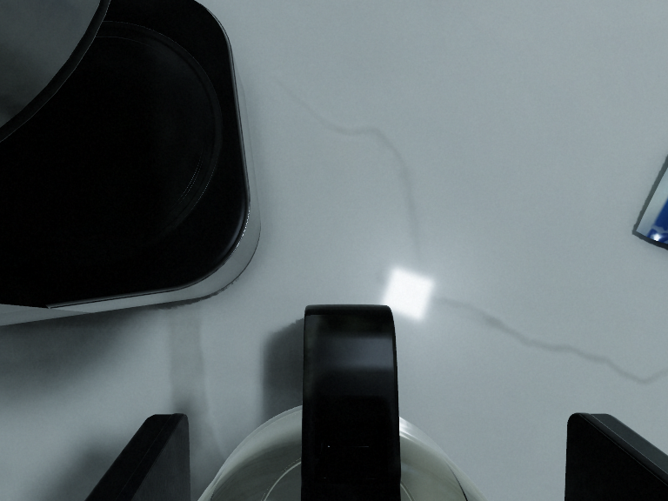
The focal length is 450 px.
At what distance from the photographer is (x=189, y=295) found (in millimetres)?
201

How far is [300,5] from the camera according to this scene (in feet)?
0.840

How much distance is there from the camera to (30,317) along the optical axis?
20.2 centimetres

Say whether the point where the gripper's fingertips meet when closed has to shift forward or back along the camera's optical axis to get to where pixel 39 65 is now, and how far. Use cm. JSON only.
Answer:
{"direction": "back", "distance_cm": 2.9}

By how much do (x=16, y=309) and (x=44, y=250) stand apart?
0.084 feet

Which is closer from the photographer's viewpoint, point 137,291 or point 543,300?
point 137,291

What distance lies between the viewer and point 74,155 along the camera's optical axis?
0.186 m

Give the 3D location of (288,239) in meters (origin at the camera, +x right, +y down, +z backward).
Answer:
(-0.024, -0.006, -0.231)

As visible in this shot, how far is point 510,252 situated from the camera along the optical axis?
0.766ft

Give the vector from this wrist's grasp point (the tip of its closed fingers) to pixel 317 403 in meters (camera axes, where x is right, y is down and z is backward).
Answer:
(-0.012, 0.005, -0.037)

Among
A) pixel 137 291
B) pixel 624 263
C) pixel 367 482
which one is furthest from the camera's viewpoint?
pixel 624 263

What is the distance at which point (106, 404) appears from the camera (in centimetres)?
21.4

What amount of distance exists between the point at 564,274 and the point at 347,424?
6.36 inches

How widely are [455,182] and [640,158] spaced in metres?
0.100

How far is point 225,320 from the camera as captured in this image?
0.732ft

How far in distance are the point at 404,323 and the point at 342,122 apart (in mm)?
112

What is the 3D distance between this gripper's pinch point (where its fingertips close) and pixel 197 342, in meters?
0.158

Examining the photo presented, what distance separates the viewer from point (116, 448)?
21.1 centimetres

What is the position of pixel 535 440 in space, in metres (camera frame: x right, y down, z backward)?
(0.096, 0.091, -0.217)

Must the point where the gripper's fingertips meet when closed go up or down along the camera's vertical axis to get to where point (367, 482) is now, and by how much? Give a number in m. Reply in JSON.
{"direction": "down", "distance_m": 0.025}

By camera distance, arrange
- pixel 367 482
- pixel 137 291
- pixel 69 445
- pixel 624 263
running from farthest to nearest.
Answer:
pixel 624 263 → pixel 69 445 → pixel 137 291 → pixel 367 482

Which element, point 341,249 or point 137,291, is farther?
point 341,249

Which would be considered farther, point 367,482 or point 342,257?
point 342,257

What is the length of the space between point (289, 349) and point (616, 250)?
0.175 m

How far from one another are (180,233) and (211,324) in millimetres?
60

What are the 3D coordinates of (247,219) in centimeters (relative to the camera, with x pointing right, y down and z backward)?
(-3.7, -1.3, -18.7)

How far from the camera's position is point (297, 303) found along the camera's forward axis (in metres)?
0.226
